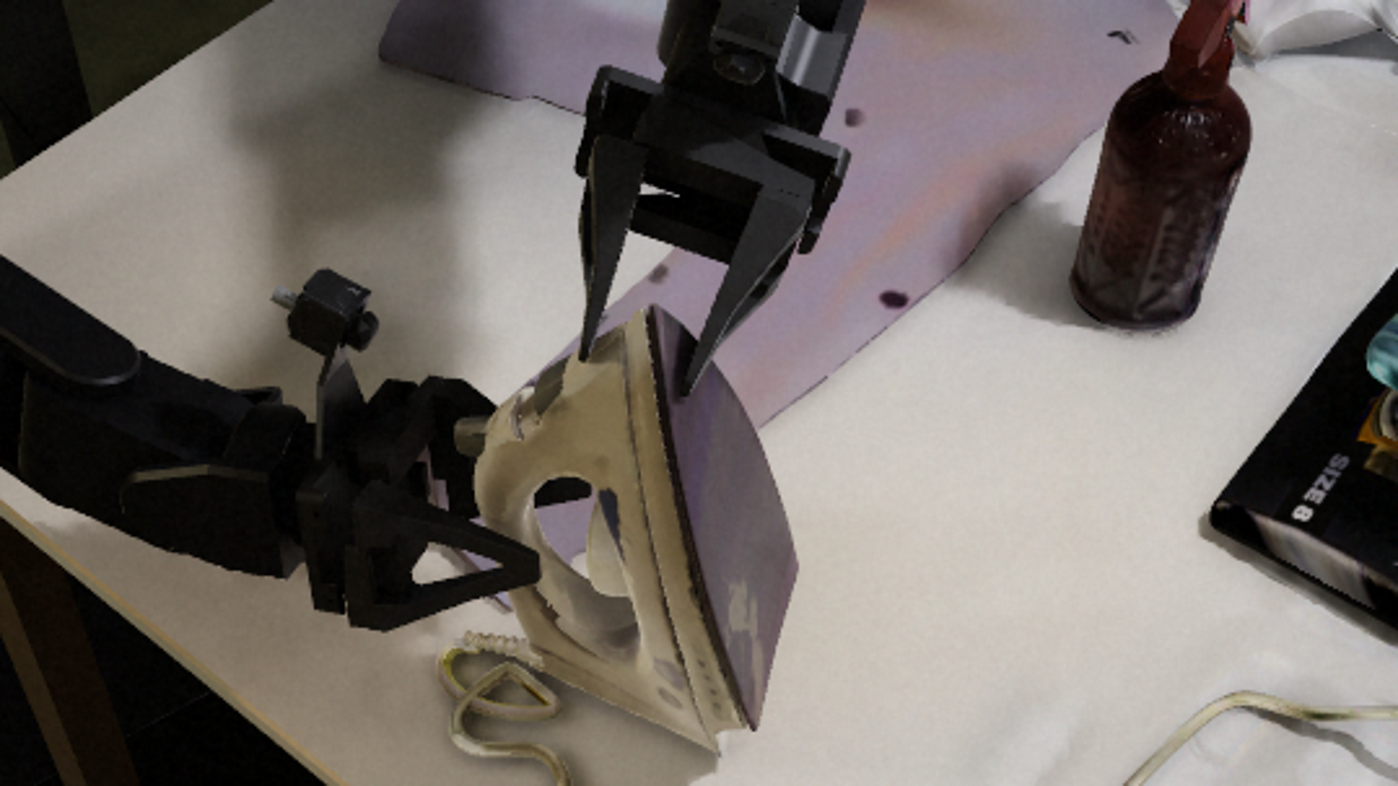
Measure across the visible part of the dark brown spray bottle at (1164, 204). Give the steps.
Physical size ~ 7.0 cm
Opposite edges: (1092, 187), (1226, 220)
Apparent size = sqrt((1226 - 1092)**2 + (220 - 187)**2) = 138 px
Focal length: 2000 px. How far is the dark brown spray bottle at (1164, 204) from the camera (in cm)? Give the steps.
Depth = focal length * physical size / apparent size = 2000 * 7.0 / 138 = 101.4 cm
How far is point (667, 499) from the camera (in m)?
0.78
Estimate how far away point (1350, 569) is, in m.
0.96
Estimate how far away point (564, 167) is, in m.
1.16
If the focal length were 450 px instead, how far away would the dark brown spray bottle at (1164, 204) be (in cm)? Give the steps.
Depth = focal length * physical size / apparent size = 450 * 7.0 / 138 = 22.8 cm
